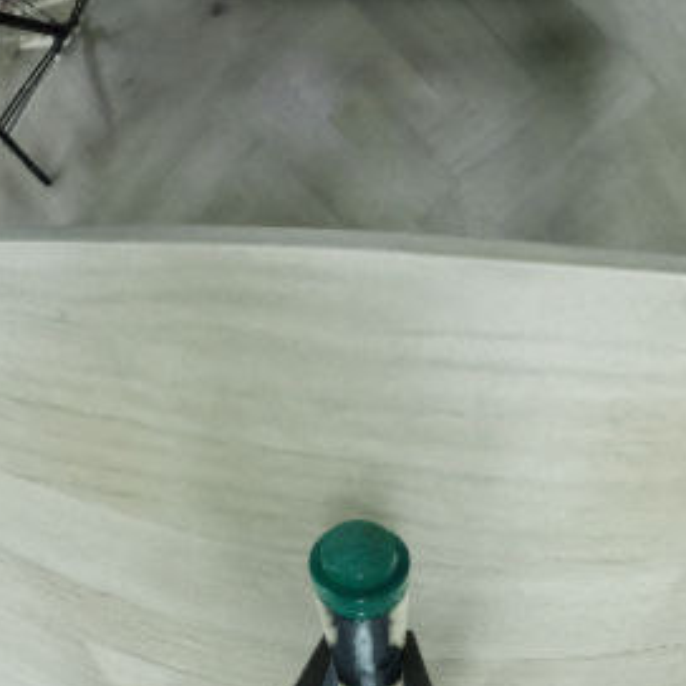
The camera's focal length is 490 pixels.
the spot at pixel x=160, y=142 vs the spot at pixel x=422, y=298, which is further away
=> The spot at pixel x=160, y=142
The spot at pixel x=369, y=361 or the marker @ x=366, y=571, farther from camera?
=> The spot at pixel x=369, y=361
Estimate the camera's range to the spot at pixel x=606, y=354. Use inches. Round it.
=> Roughly 4 inches
I need to know: is the spot at pixel x=369, y=435 over 2.6 inches from the camera? Write 1 for yes and 0 for no.
=> 1
Check: the spot at pixel x=6, y=99 nearer than 20 inches to camera? Write 1 for yes and 0 for no.
=> 0
What's the camera's distance to the spot at pixel x=503, y=334? Use inches. Round it.
=> Roughly 4 inches
